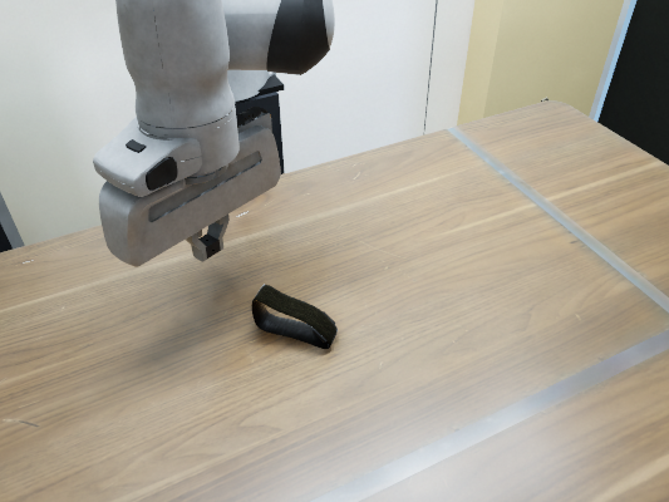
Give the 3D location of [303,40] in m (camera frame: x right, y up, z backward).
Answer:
(-0.028, 0.188, -0.539)

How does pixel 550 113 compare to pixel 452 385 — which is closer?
pixel 452 385

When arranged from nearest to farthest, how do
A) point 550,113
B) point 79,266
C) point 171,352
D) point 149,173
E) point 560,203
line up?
point 149,173, point 171,352, point 79,266, point 560,203, point 550,113

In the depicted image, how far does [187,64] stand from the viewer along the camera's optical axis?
0.475m

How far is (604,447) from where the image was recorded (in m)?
0.546

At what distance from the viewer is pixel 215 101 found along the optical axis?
511mm

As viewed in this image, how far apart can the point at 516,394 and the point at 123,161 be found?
0.421 meters

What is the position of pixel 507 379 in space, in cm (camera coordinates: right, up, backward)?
(17.0, -12.6, -60.1)

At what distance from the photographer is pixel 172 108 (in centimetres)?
49.7

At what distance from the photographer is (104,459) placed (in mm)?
535

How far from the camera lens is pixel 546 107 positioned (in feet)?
3.320

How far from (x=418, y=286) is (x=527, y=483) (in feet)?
0.810

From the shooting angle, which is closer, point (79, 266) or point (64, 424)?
point (64, 424)

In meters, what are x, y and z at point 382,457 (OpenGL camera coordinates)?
(0.042, -0.183, -0.538)

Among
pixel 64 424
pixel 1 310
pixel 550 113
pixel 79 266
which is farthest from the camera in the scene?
pixel 550 113

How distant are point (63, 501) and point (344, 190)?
511 millimetres

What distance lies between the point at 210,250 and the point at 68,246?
0.795 feet

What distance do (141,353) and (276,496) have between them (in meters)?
0.217

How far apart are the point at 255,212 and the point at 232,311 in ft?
0.590

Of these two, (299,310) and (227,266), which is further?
(227,266)

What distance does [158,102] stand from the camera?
0.497 m

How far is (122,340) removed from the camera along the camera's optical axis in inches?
25.14

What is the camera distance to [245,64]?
56.8cm
